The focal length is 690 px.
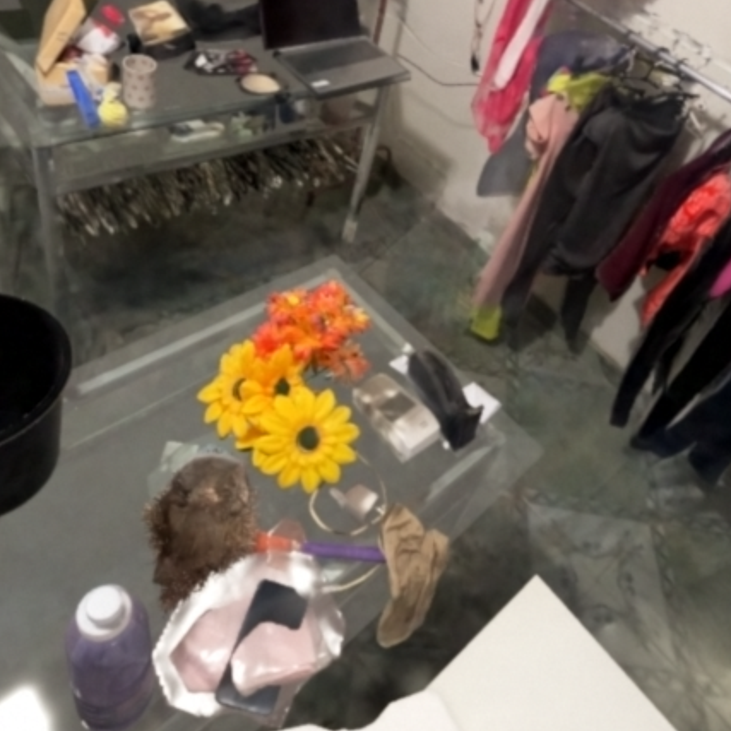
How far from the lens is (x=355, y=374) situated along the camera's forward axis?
102.4 cm

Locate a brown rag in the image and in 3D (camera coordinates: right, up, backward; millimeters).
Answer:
(416, 550), at (89, -263, -1051)

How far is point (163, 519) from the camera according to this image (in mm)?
956

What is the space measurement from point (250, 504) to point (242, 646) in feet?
0.60

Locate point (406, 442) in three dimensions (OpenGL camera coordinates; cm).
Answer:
(8.1, -12.3, -115.2)

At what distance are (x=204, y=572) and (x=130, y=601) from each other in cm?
18.9

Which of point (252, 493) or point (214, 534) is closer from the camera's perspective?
point (214, 534)

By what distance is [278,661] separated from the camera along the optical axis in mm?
940

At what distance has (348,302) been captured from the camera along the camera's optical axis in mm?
999

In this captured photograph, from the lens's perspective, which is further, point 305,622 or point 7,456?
point 305,622

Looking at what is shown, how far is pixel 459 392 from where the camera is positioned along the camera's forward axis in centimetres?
121.7

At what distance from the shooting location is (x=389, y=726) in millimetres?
887

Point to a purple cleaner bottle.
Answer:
[117,680]

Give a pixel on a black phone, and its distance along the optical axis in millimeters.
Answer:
(266, 608), 982 millimeters

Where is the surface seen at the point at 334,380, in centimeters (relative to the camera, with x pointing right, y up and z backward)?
(-3.0, -2.0, -100.0)

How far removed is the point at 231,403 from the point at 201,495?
124mm

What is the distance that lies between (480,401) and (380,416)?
0.21 m

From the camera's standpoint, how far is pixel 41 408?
892mm

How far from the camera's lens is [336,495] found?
3.635 ft

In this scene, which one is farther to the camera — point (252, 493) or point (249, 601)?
point (252, 493)

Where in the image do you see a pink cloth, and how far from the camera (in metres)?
(197, 675), 0.936 metres
